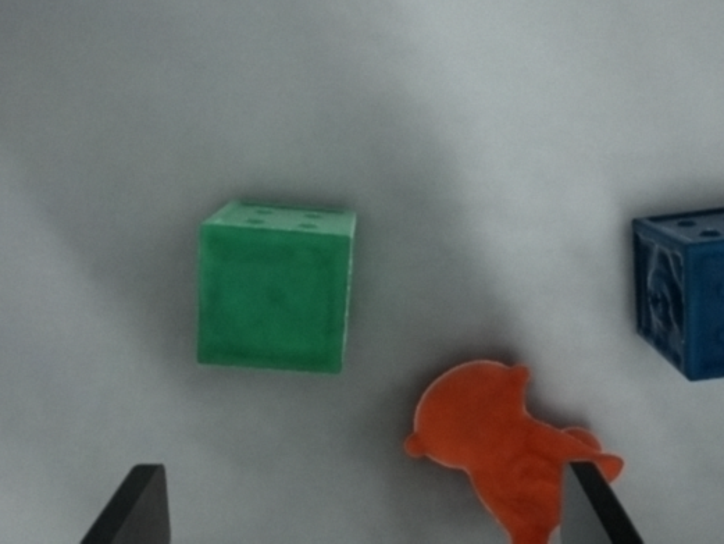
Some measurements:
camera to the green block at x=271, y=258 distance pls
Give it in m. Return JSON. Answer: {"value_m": 0.245}
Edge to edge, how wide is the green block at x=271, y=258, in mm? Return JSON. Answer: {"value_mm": 55}
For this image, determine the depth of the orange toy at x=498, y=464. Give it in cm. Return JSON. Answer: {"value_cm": 28.7}
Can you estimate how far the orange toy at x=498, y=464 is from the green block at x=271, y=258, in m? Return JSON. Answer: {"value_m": 0.131}
